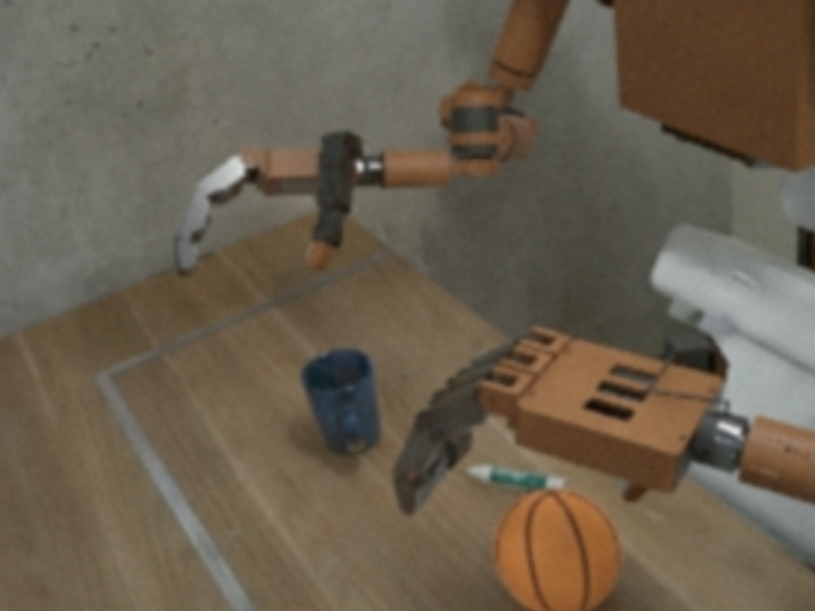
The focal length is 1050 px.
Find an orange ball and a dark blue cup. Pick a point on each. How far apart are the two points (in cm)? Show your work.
Orange ball: at (559, 556), depth ~ 92.1 cm
Dark blue cup: at (344, 411), depth ~ 116.3 cm
Difference in the image plane ~ 21.4 cm
Depth difference = 116.3 - 92.1 = 24.2 cm
Distance = sqrt(difference in the image plane**2 + depth difference**2) = sqrt(21.4**2 + 24.2**2) = 32.3 cm
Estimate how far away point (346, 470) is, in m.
1.219
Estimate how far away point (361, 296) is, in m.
1.536
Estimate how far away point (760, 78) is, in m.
1.144
